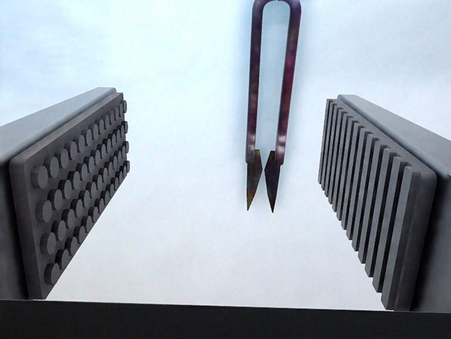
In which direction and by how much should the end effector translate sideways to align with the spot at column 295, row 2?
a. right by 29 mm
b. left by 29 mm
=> a.
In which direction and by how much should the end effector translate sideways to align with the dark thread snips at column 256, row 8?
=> right by 13 mm
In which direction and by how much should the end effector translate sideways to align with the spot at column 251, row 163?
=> right by 13 mm
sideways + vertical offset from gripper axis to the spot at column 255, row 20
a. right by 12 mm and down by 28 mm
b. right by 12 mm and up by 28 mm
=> b.
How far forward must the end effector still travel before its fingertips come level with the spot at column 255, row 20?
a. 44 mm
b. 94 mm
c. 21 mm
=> b.
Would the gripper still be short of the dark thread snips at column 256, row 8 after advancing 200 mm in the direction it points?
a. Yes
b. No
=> b.
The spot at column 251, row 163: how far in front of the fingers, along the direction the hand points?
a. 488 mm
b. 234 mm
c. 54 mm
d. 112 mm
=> d.
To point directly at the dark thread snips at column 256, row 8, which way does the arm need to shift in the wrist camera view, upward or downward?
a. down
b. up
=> b.
